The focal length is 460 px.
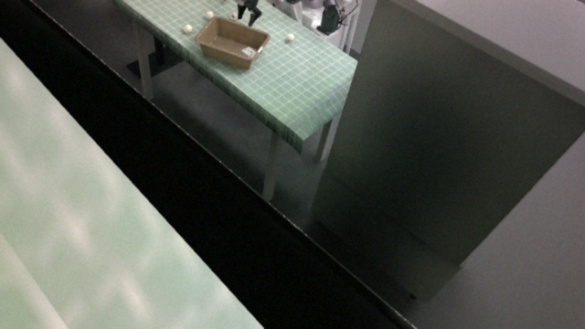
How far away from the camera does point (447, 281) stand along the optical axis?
2.040 metres

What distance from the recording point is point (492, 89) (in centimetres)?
139.2

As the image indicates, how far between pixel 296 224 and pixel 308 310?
1.583 ft

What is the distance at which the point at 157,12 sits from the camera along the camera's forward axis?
2.356 meters

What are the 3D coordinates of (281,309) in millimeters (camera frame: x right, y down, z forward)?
(-51, 698, 2234)

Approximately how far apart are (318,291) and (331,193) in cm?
50.7

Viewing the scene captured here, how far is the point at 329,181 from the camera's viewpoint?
7.196 ft

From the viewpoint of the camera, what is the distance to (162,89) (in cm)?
304.6

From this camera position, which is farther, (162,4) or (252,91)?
(162,4)

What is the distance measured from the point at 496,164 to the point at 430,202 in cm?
35.7

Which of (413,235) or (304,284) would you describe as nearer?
(413,235)

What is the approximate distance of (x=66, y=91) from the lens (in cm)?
291.6

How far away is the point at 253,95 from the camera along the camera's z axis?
6.795ft

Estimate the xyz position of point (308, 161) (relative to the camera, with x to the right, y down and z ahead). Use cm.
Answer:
(9.8, -2.0, 283.3)

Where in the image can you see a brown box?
[249, 44]

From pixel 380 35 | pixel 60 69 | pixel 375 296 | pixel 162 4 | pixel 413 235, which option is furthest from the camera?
pixel 60 69

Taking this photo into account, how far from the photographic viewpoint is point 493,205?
1.635m

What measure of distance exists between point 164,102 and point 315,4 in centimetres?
113.9
